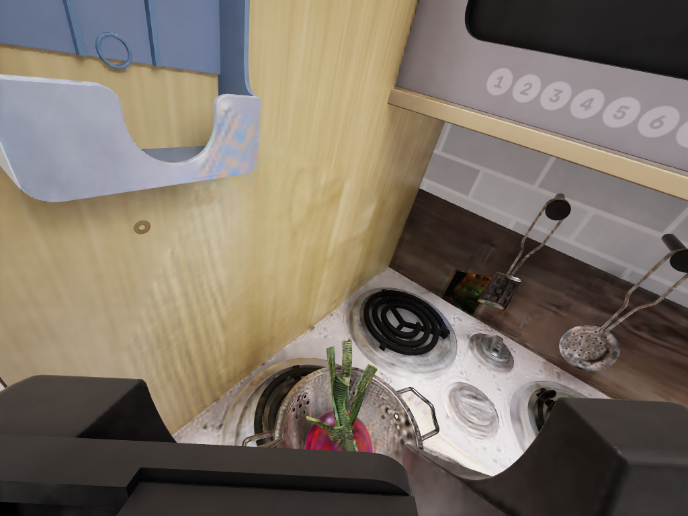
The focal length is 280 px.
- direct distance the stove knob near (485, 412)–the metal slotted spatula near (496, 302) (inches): 5
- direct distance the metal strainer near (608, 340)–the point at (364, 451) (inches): 10
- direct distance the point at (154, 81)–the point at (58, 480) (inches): 4
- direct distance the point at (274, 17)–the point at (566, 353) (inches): 14
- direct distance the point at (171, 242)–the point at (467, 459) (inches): 11
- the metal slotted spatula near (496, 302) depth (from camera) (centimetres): 32
